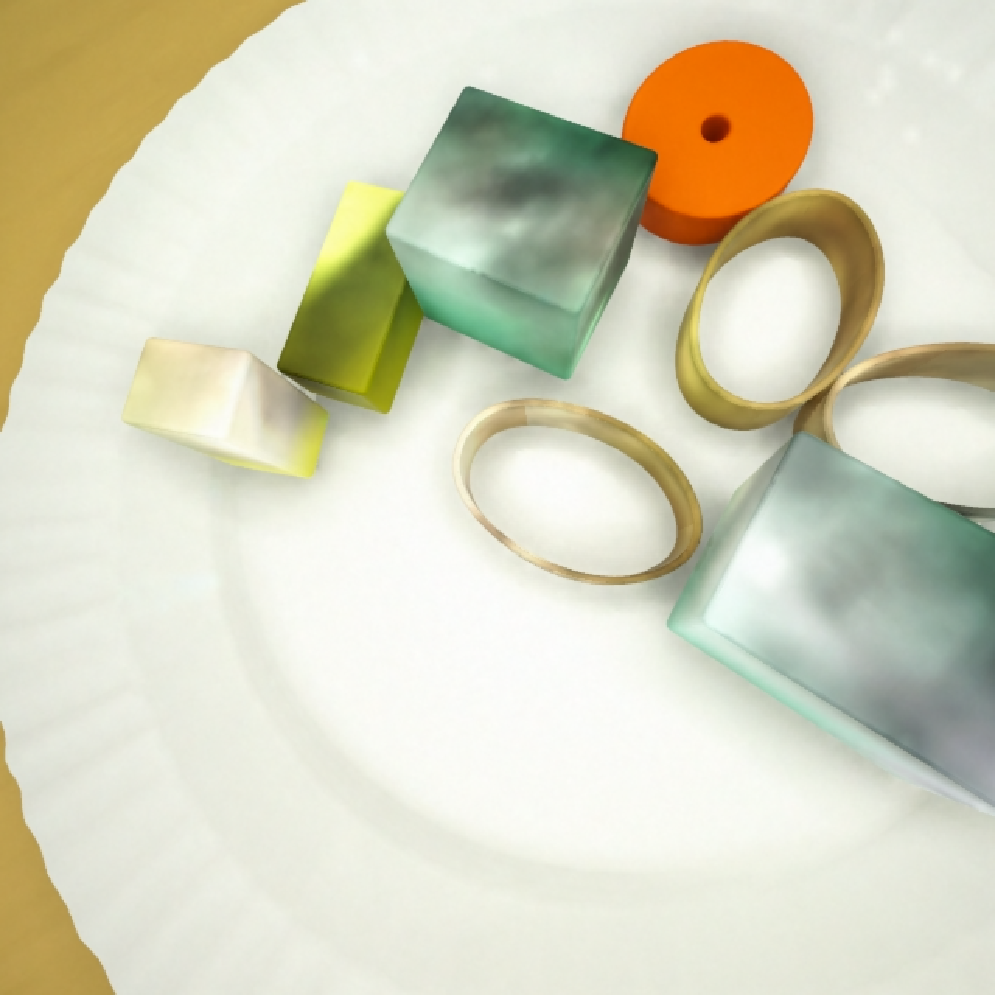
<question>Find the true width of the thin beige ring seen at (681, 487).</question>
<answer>2.9 cm</answer>
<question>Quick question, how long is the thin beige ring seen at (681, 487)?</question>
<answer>4.5 cm</answer>
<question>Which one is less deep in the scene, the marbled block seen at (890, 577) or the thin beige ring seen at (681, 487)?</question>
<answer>the marbled block</answer>
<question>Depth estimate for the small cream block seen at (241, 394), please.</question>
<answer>7.9 cm</answer>
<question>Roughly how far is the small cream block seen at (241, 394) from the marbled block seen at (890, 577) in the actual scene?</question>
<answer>9.5 cm</answer>
